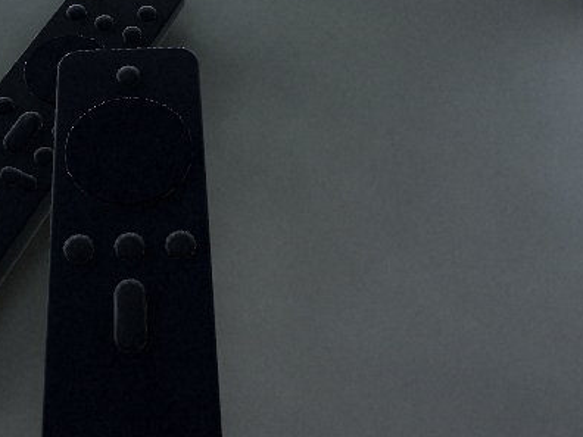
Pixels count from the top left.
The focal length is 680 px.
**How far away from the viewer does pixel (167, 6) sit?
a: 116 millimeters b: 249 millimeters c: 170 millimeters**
b

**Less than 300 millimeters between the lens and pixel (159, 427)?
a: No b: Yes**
b

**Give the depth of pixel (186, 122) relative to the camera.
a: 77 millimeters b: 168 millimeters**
b

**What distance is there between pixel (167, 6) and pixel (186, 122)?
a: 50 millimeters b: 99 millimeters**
b

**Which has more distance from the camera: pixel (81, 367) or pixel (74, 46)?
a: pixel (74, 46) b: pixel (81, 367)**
a

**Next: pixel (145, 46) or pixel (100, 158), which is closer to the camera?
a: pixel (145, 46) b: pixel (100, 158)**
b

